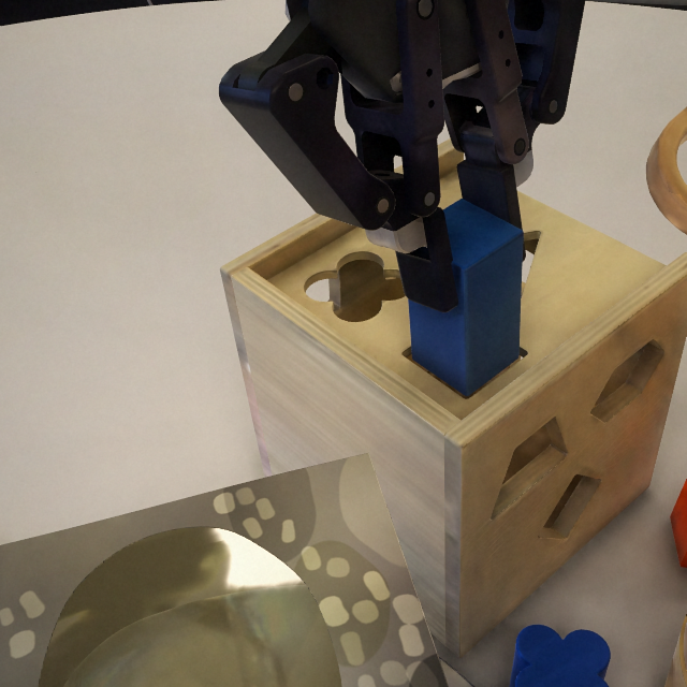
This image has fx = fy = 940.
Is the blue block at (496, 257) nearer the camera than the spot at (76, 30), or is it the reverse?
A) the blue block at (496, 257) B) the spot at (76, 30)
A
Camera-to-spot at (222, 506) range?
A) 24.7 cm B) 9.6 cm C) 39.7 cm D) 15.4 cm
A
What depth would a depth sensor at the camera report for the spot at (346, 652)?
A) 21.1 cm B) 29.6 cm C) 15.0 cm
A
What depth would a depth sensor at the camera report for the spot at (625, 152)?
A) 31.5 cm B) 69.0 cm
B
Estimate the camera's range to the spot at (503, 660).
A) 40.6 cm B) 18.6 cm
A
